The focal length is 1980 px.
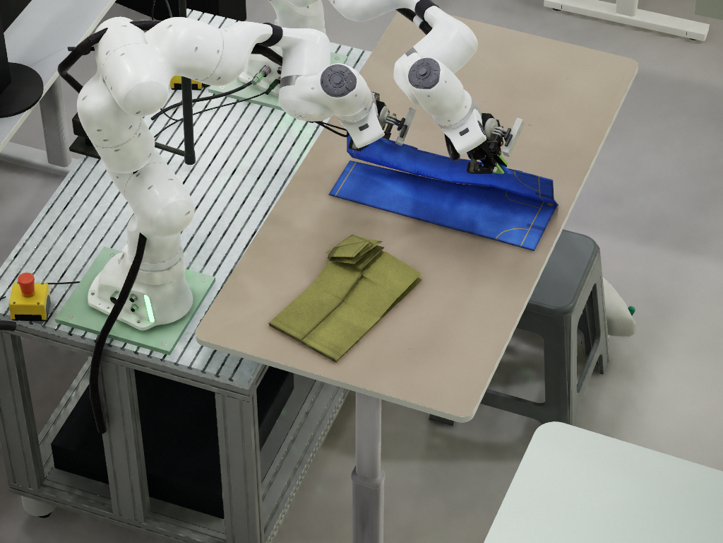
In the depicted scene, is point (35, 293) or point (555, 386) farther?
point (555, 386)

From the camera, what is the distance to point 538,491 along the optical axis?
3.718m

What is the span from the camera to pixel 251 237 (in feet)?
14.474

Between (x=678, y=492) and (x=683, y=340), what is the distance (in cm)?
153.5

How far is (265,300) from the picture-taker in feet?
13.338

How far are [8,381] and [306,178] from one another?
804mm

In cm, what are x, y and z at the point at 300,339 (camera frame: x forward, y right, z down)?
(397.3, -12.3, 13.6)

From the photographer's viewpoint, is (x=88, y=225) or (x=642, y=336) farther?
(x=642, y=336)

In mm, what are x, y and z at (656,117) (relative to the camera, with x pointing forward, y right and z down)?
(5862, 877, -458)

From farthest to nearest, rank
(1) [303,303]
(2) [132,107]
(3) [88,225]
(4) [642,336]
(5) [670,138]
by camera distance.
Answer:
(5) [670,138]
(4) [642,336]
(3) [88,225]
(1) [303,303]
(2) [132,107]

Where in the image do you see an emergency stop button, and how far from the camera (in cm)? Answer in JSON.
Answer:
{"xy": [35, 300], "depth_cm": 419.4}

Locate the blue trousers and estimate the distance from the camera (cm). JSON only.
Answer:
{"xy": [508, 215], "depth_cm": 424.3}

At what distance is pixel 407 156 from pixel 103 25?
793 mm

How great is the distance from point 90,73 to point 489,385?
1718mm

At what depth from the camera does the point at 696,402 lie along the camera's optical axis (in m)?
5.056

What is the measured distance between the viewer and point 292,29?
12.943ft

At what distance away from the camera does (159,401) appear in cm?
473.5

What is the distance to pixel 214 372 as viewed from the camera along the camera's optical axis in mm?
4118

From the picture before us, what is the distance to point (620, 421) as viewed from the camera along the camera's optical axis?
5012 millimetres
